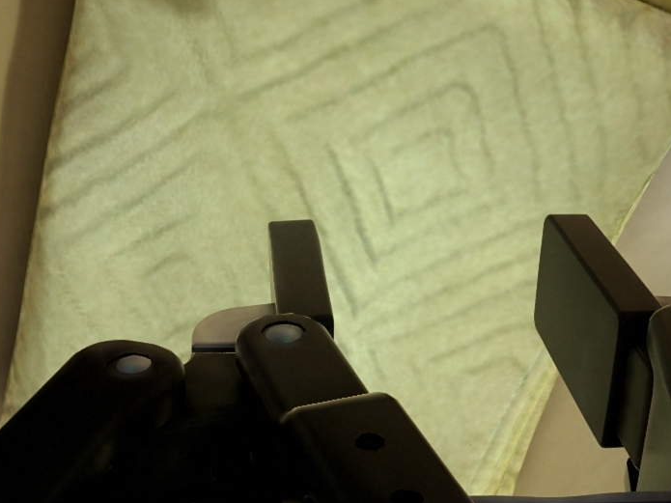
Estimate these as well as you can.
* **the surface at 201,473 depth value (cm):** 12.1
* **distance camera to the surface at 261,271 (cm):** 27.2
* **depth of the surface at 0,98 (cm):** 28.4
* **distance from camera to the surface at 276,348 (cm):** 12.1
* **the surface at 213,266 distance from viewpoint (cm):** 27.1
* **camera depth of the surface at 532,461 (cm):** 35.0
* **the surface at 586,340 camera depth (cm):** 15.1
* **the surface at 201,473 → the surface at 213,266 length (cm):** 15.2
